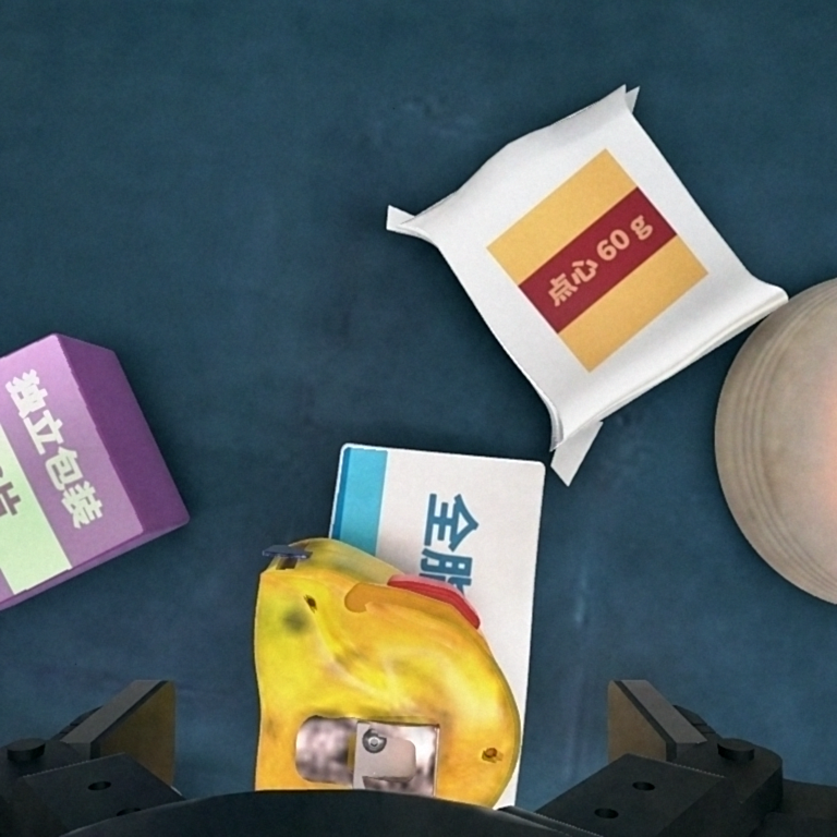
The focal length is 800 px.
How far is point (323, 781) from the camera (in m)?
0.195
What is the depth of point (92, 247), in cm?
28.0
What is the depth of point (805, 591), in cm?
27.5
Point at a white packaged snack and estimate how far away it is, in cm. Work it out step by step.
Pixel: (555, 231)
Endpoints: (503, 147), (667, 378)
Size in the image = √((667 - 503)² + (378 - 147)²) = 283 px
True size ≈ 9.1 cm
Depth = focal length · true size / size in the image = 800 · 9.1 / 283 = 25.7 cm
